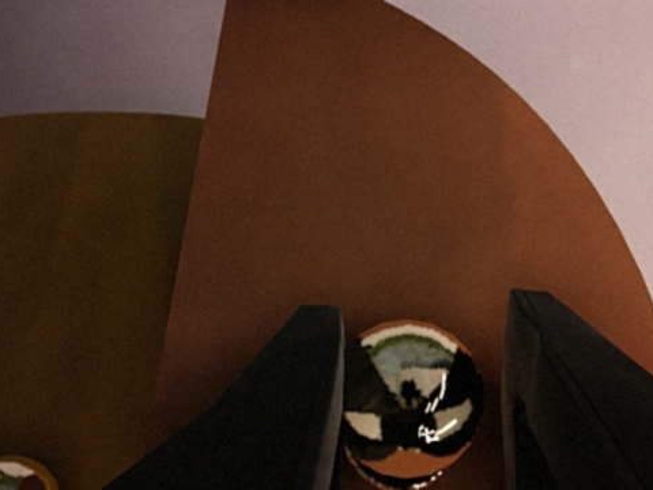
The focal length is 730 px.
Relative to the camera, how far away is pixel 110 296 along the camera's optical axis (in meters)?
0.182

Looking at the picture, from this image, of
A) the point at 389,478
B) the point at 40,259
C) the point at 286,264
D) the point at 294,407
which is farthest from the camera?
the point at 40,259

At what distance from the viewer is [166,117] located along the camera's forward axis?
0.704ft

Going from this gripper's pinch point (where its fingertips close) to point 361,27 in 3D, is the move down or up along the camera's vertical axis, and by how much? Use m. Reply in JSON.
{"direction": "up", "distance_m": 0.057}

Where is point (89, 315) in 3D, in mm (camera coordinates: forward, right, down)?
(179, -57, 17)

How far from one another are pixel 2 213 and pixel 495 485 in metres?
0.154

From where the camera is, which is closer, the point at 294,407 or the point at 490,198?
the point at 294,407

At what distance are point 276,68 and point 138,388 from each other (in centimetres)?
8.0

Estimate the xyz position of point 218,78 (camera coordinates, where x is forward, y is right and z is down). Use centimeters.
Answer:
(13.9, -2.0, -3.2)

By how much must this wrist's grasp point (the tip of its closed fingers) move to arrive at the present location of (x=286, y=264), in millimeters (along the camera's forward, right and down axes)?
(20, -16, -10)

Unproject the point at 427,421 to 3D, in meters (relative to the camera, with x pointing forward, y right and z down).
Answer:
(0.079, 0.011, 0.019)

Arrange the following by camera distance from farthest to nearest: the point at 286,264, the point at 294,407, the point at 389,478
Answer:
the point at 286,264 → the point at 389,478 → the point at 294,407

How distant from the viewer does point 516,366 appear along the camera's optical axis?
0.276 feet

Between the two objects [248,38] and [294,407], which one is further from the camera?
[248,38]

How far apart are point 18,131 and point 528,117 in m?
0.149

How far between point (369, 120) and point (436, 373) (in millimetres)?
64

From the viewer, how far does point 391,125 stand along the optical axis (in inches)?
5.17

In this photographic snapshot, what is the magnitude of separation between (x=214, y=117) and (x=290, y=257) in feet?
0.111

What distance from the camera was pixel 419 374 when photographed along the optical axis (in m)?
0.080

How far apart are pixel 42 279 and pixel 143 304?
27mm

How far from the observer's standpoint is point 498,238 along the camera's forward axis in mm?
117

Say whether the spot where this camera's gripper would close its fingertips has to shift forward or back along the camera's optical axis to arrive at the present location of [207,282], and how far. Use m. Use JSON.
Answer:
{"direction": "forward", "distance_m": 0.018}

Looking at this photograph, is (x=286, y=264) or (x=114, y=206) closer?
(x=286, y=264)

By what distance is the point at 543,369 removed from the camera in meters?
0.068

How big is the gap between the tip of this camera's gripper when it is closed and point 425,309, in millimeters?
16

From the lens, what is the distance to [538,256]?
115mm

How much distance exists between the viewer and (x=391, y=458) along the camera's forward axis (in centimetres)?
8.1
